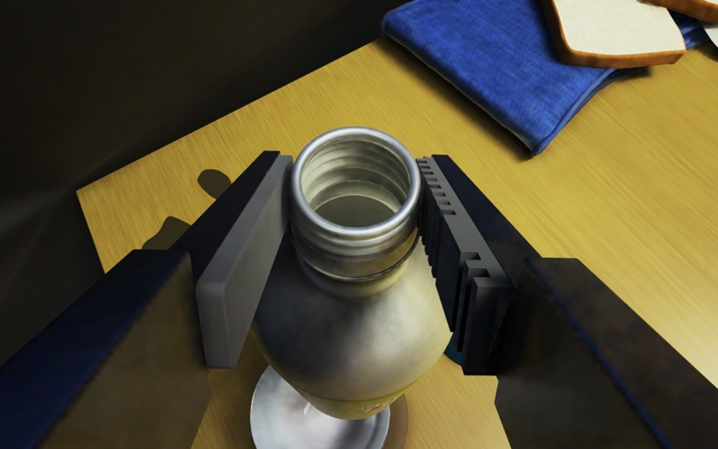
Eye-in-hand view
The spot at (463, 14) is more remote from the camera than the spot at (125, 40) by 5 inches.
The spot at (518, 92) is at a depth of 15 inches.
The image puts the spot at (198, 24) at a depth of 13 inches.
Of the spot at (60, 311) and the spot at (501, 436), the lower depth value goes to the spot at (501, 436).
